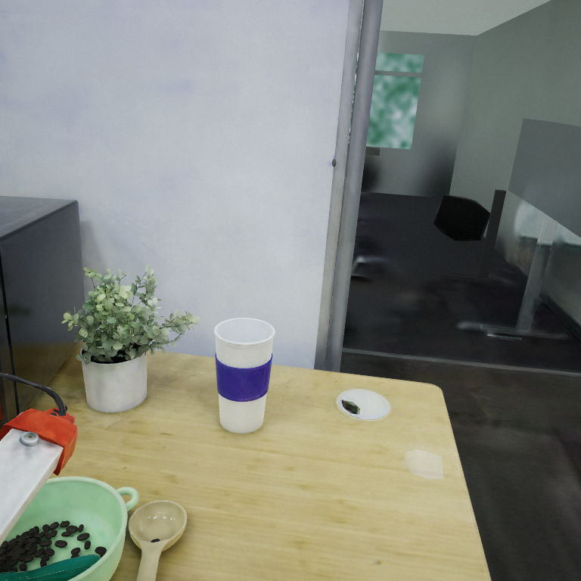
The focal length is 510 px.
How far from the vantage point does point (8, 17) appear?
0.894 meters

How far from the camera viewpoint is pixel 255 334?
79.9cm

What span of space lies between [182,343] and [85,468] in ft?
1.276

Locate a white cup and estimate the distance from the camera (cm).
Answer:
[253,340], 80.3 cm

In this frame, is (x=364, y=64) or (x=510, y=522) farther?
(x=510, y=522)

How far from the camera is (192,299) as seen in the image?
1.024 metres

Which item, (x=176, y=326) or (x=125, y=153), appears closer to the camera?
(x=176, y=326)

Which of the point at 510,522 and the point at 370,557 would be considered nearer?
the point at 370,557

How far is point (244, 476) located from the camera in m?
0.699

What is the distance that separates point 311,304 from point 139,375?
13.93 inches

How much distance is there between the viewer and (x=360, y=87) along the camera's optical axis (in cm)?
86.8

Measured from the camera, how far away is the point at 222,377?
0.749 meters

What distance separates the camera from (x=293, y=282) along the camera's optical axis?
992 mm

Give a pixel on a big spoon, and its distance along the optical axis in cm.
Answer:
(154, 525), 61.0 cm

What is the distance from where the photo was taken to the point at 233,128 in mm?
915

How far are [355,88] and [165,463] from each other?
2.192 feet

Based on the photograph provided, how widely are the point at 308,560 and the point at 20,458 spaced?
363 mm

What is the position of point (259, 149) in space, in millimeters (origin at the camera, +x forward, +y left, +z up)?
(922, 56, 253)

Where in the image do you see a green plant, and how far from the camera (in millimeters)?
[125, 359], 793 millimeters

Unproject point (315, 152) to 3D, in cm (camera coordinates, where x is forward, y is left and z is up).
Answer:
(91.3, -4.5, 24.6)
